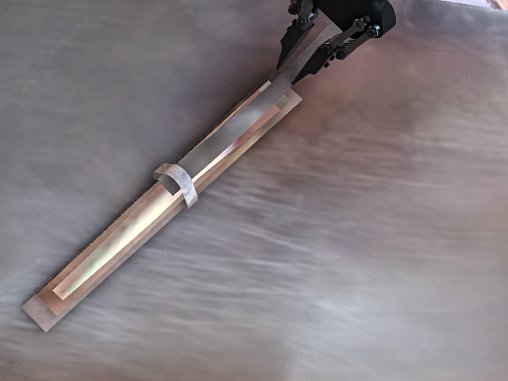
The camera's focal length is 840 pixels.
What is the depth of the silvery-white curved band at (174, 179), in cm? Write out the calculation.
Real span ≈ 4.4 cm
Endpoints: (160, 165), (196, 201)
Span in pixels = √((196 - 160)² + (201 - 165)²) = 51 px
Distance from the camera = focal length · real span / span in pixels = 840 · 4.4 / 51 = 72.5 cm
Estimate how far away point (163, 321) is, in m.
0.72
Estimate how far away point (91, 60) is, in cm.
78.1
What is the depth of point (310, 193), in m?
0.79
